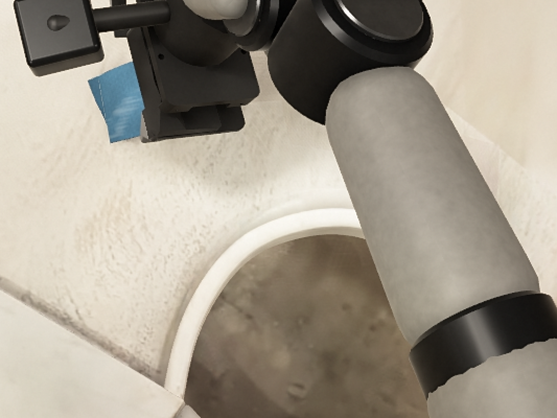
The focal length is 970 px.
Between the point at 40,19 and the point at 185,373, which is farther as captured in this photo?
the point at 185,373

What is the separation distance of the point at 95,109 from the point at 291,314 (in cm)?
87.0

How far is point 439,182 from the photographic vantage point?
1.327 ft

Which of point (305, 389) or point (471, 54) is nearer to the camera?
point (471, 54)

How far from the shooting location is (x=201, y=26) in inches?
21.55

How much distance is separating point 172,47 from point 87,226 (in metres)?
0.171

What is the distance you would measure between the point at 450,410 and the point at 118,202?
0.373 metres

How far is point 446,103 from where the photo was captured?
2.391 ft

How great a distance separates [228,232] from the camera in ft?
2.276

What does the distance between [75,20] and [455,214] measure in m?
0.256

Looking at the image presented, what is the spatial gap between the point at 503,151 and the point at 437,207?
0.343 metres

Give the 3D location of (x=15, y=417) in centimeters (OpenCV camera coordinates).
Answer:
(-17.3, 13.7, 63.7)

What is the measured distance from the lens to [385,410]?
1511 millimetres

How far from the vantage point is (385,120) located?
42.0 cm

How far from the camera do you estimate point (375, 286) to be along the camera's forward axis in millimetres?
1551

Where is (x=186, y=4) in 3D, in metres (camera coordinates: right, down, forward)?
(-0.051, -0.114, 0.542)

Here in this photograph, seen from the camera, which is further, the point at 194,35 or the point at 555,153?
the point at 555,153

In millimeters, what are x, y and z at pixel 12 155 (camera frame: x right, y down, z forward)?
(-190, -38, 694)

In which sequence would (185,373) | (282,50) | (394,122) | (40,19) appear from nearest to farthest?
1. (394,122)
2. (282,50)
3. (40,19)
4. (185,373)

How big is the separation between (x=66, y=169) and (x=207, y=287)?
13.4cm

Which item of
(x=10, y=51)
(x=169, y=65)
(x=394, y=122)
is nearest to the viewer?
(x=394, y=122)

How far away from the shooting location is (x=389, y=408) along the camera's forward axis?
1513 millimetres

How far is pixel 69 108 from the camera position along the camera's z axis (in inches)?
27.74
